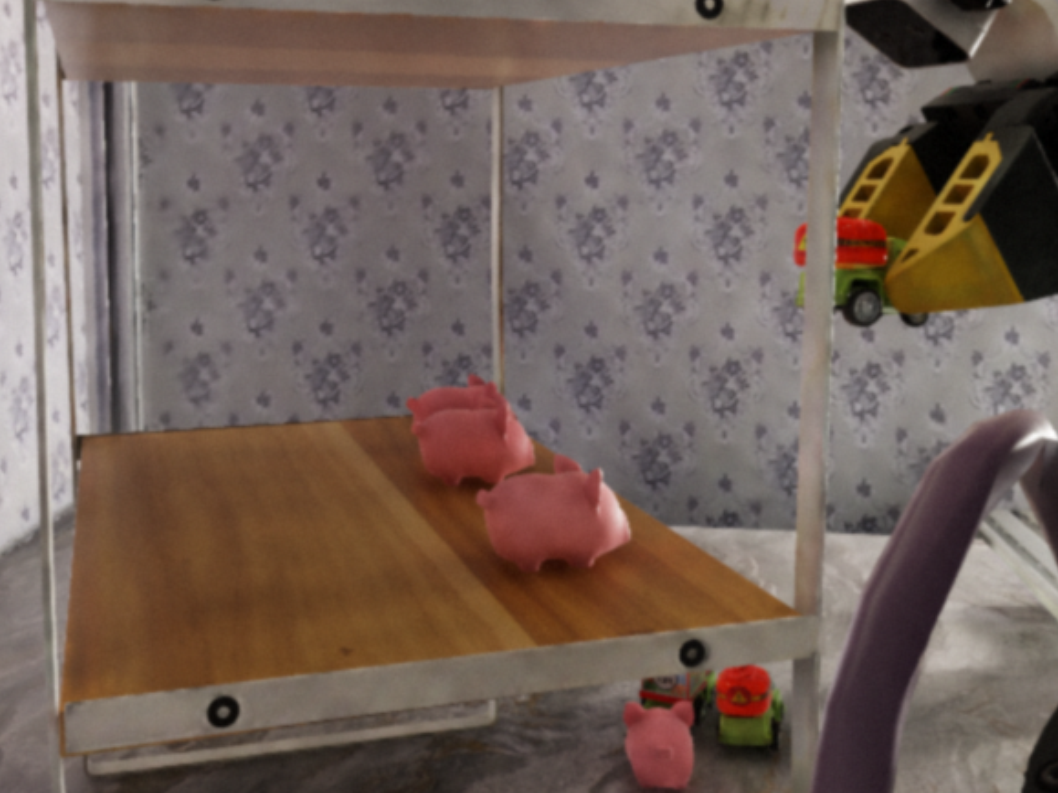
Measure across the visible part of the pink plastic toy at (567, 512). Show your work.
Real span ≈ 4.1 cm
Endpoints: (493, 547), (611, 492)
Span in the image = √((611 - 493)² + (547 - 492)²) = 130 px
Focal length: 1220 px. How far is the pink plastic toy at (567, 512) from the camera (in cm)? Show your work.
Distance from the camera = focal length · real span / span in the image = 1220 · 4.1 / 130 = 38.5 cm
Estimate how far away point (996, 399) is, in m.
1.019
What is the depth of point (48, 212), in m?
0.989
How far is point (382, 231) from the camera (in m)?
1.067
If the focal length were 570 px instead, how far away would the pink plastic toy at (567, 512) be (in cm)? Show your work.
Distance from the camera = focal length · real span / span in the image = 570 · 4.1 / 130 = 18.0 cm
